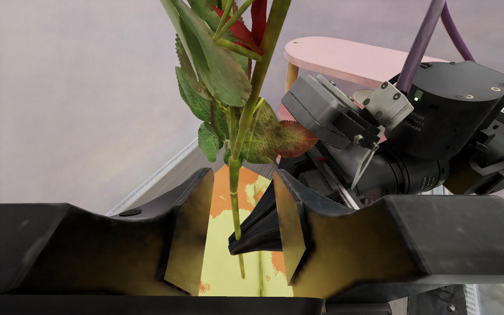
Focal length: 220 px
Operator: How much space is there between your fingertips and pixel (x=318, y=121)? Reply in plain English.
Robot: Pixel (x=318, y=121) is located 5.4cm from the end effector's fingertips.
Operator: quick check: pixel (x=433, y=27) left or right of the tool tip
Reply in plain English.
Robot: The lateral correction needed for pixel (x=433, y=27) is to the right.
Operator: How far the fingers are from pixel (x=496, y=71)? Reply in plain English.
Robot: The Euclidean distance from the gripper fingertips to pixel (x=496, y=71) is 19.1cm.
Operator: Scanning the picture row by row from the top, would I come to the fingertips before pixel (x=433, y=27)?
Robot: No.
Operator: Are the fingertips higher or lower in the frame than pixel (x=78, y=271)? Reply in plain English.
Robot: The fingertips are higher in the frame.
